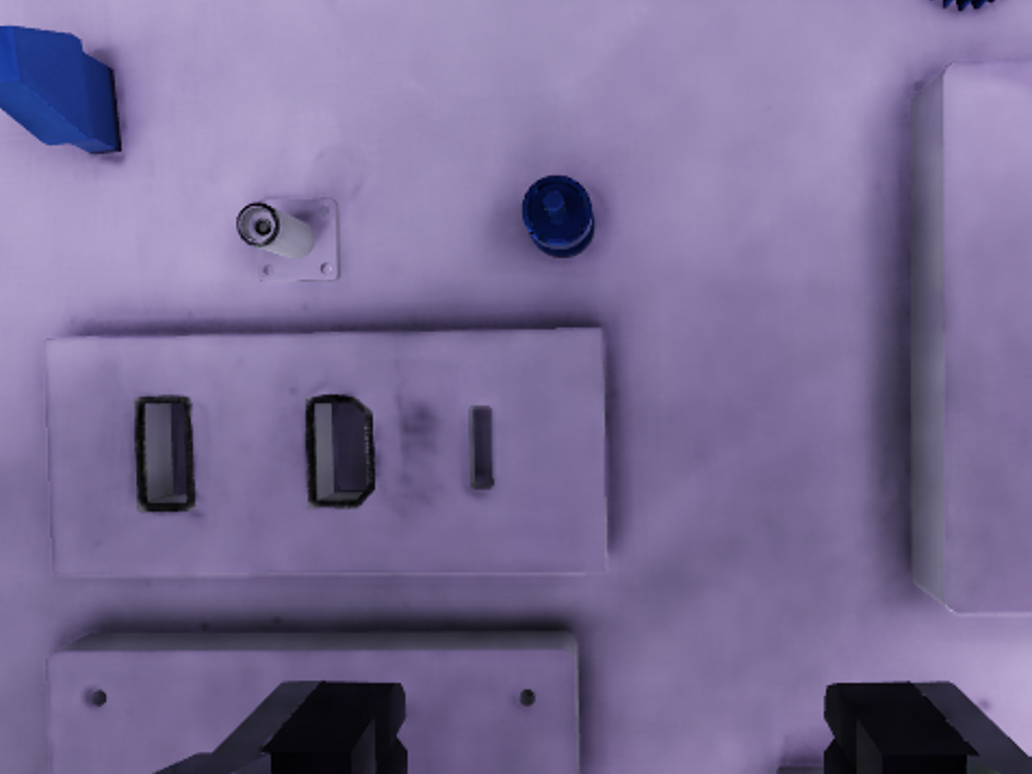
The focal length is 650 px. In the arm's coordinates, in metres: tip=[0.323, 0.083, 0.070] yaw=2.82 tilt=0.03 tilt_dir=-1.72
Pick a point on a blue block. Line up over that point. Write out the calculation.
Blue block: pixel (59, 85)
Spot straight below the gripper: (613, 585)
Offset right in the picture ≈ -0.104 m
Offset up in the picture ≈ 0.102 m
Picture right, in the arm's axes = (cos(yaw), sin(yaw)) = (cos(2.82), sin(2.82)) = (-0.949, 0.316)
Picture up, in the arm's axes = (-sin(yaw), cos(yaw)) = (-0.316, -0.949)
Move = offset right · picture right + offset up · picture up = -0.104 · (-0.949, 0.316) + 0.102 · (-0.316, -0.949) = (0.066, -0.130) m
Target = tip + move = (0.323, 0.083) + (0.066, -0.130) = (0.389, -0.047) m
Distance to move = √(0.066² + (-0.130)²) = 0.146 m
Lined up to begin with (within 0.02 m)? 0.146 ≥ 0.02, so no
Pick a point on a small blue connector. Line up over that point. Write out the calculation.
Small blue connector: pixel (551, 228)
Spot straight below the gripper: (613, 585)
Offset right in the picture ≈ -0.011 m
Offset up in the picture ≈ 0.074 m
Picture right, in the arm's axes = (cos(yaw), sin(yaw)) = (cos(2.82), sin(2.82)) = (-0.949, 0.316)
Picture up, in the arm's axes = (-sin(yaw), cos(yaw)) = (-0.316, -0.949)
Move = offset right · picture right + offset up · picture up = -0.011 · (-0.949, 0.316) + 0.074 · (-0.316, -0.949) = (-0.013, -0.074) m
Target = tip + move = (0.323, 0.083) + (-0.013, -0.074) = (0.310, 0.009) m
Distance to move = √((-0.013)² + (-0.074)²) = 0.075 m
Lined up to begin with (within 0.02 m)? 0.075 ≥ 0.02, so no
